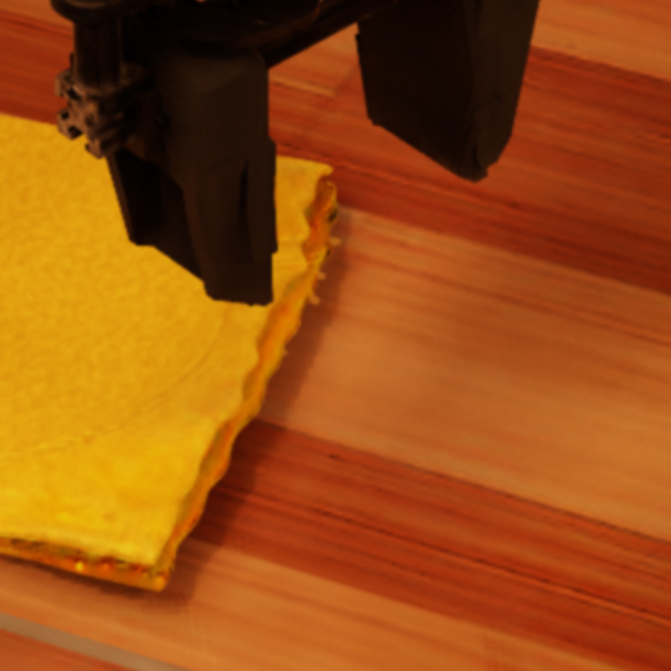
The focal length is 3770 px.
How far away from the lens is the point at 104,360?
642mm

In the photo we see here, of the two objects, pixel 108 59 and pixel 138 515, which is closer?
pixel 108 59

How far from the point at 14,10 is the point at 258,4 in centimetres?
17.8

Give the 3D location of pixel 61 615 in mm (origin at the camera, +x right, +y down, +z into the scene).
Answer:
(-44, 45, 603)

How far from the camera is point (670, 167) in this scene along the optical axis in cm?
69.2

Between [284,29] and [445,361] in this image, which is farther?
[445,361]

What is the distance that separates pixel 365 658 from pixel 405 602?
0.01 m

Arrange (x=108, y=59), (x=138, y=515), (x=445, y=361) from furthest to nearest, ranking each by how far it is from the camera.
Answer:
(x=445, y=361)
(x=138, y=515)
(x=108, y=59)

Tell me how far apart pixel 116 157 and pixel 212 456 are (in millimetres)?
62

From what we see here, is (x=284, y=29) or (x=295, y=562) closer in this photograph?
(x=284, y=29)

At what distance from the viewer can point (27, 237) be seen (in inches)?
26.26

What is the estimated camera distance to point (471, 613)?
0.60 meters

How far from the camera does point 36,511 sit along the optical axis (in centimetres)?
61.1

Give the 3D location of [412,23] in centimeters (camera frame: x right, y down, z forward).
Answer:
(1.2, -5.0, 60.6)

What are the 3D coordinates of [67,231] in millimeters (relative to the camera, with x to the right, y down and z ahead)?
(-48, -18, 668)

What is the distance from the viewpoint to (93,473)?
24.24 inches

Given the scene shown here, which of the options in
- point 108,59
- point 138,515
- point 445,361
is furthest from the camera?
point 445,361

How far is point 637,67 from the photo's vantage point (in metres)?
0.71

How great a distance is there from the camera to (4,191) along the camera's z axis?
0.68 m

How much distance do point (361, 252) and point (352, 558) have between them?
0.08 meters

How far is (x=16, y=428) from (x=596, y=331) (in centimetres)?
10.4

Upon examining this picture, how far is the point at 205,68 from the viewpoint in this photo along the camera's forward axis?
55.4cm

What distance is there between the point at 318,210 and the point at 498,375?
4.9cm
